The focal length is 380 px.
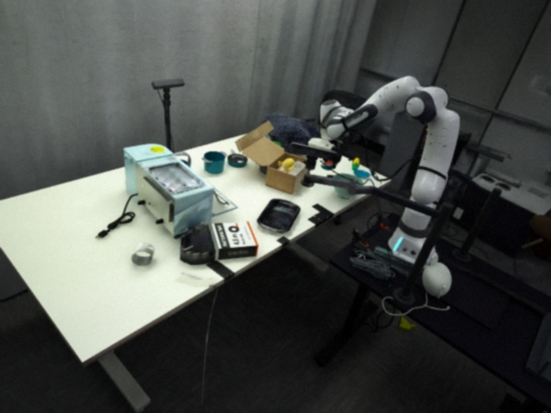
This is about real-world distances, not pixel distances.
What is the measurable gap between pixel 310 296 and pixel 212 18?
5.840 feet

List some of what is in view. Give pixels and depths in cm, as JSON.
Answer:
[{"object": "black baking tray", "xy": [276, 209], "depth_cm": 182.3}, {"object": "rectangular metallic tray", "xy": [172, 177], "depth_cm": 154.2}, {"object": "light blue toaster oven", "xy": [170, 206], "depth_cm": 142.9}, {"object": "brown box", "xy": [261, 151], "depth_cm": 202.0}]

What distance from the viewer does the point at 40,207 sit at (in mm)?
1572

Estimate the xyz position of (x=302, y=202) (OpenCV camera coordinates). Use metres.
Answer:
(0.136, -0.019, 1.915)

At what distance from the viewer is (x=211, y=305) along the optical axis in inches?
89.27

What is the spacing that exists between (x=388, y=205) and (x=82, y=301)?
2902 mm

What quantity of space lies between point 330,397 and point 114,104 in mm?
1864

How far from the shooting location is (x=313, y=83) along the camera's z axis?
3.193m

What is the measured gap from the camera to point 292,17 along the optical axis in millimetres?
2710

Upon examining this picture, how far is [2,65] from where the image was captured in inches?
61.50

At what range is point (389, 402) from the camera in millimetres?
1927

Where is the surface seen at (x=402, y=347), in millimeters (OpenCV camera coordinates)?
(741, 821, 2225)

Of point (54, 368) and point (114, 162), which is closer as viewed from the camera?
point (54, 368)

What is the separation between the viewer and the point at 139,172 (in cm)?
158.3

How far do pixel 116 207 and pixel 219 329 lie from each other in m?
0.915

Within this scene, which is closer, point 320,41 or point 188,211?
point 188,211

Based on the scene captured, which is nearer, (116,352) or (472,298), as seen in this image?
(472,298)

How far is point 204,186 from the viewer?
151.9 cm
